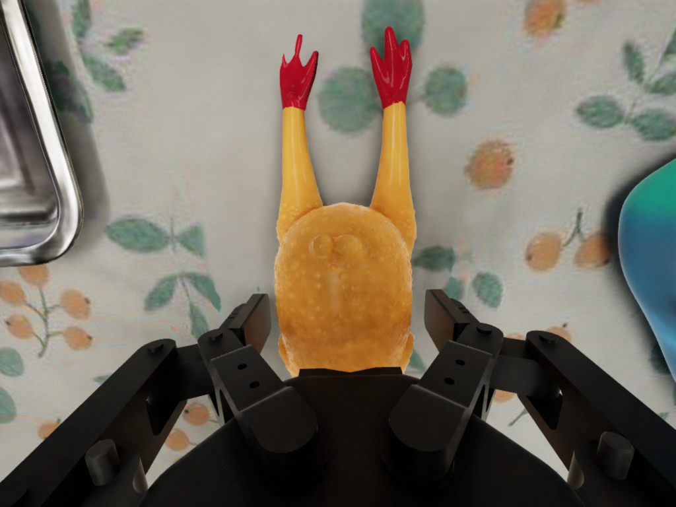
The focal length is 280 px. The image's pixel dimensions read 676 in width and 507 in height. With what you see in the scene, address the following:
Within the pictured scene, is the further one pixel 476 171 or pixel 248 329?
pixel 476 171

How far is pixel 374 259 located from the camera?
0.102 m

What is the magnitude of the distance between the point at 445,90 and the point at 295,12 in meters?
0.081

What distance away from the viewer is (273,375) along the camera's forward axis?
73 millimetres

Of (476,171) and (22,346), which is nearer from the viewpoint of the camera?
(476,171)

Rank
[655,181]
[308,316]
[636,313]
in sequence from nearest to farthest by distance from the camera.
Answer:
[308,316] < [655,181] < [636,313]

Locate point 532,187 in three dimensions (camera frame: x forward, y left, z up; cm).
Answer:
(15.2, -10.6, 3.6)

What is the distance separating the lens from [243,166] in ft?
0.492

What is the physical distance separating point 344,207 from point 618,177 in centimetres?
15.4

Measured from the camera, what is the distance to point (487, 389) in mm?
83

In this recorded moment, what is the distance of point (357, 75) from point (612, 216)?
0.523ft

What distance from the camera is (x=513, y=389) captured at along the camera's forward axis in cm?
9.6

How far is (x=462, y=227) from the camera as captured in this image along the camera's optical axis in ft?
0.517

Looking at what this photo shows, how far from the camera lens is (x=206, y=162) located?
0.150 metres

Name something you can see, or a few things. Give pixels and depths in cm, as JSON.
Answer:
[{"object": "yellow rubber chicken", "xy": [369, 287], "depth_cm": 10.1}]

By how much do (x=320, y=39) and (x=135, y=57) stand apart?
9.1cm

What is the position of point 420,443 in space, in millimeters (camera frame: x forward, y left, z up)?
(51, -15, -35)

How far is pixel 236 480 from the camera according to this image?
0.177ft
